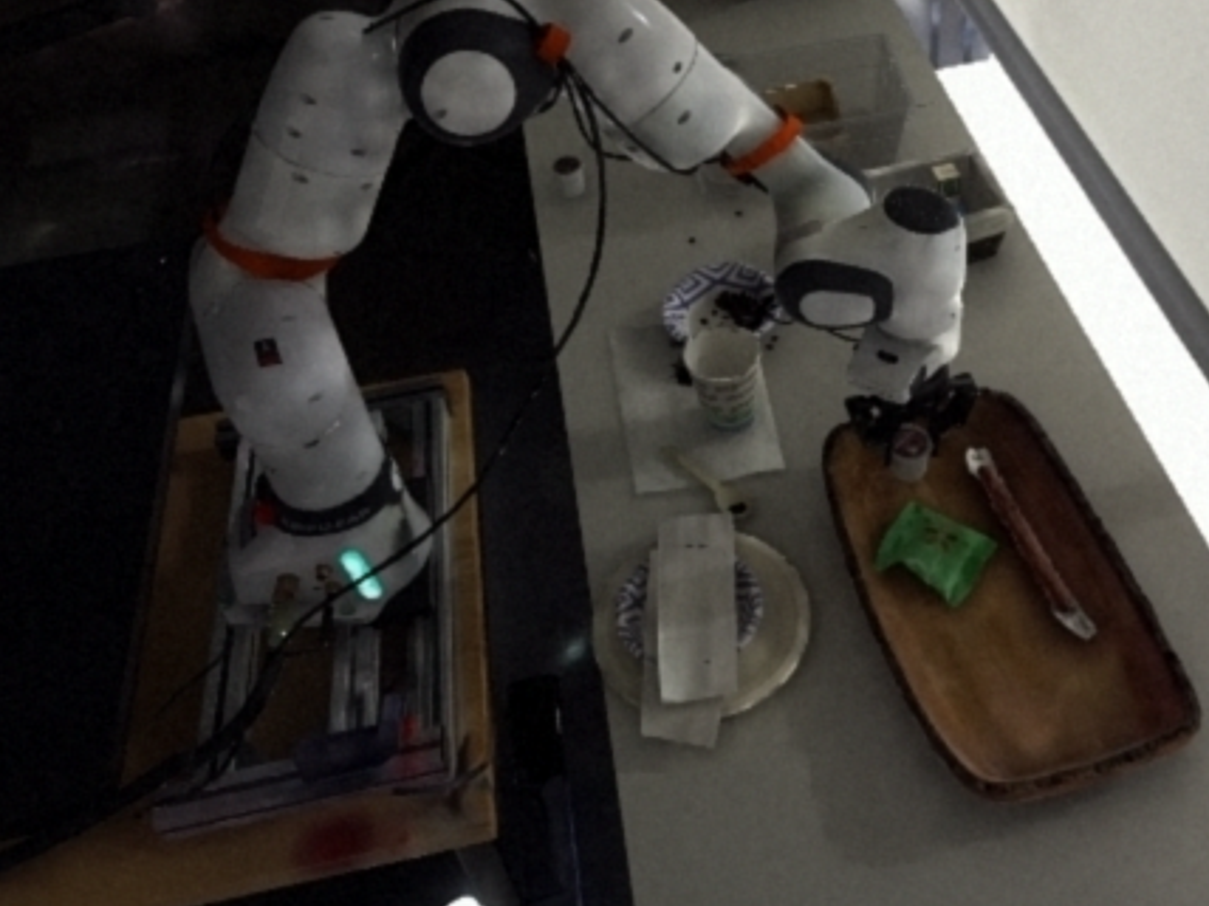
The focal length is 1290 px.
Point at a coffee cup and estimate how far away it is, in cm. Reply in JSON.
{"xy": [735, 399], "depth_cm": 146.5}
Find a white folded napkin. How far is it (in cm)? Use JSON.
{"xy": [685, 647], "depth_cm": 127.3}
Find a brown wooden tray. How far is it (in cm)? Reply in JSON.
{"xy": [1100, 707], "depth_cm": 121.8}
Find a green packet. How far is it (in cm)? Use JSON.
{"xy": [956, 565], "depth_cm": 132.4}
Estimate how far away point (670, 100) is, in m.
1.04
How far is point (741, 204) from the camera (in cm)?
183.2
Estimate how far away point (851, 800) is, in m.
1.19
